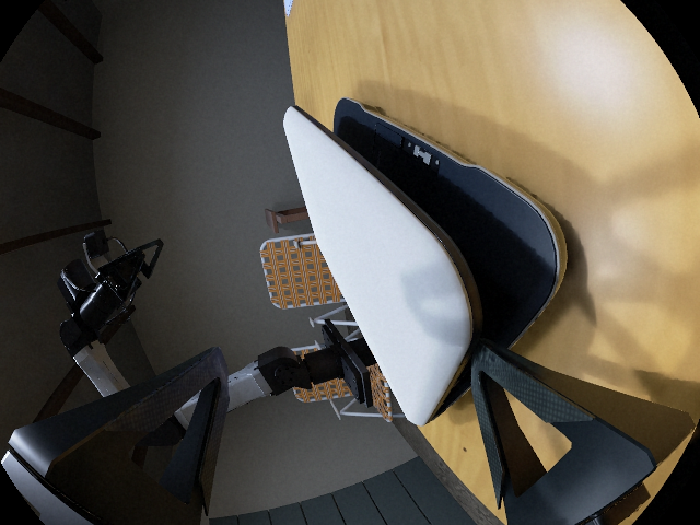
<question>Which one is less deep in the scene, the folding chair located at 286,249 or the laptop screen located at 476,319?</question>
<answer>the laptop screen</answer>
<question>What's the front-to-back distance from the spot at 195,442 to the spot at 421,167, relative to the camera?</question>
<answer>8.9 cm</answer>
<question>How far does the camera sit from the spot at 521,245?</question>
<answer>10.4 cm</answer>
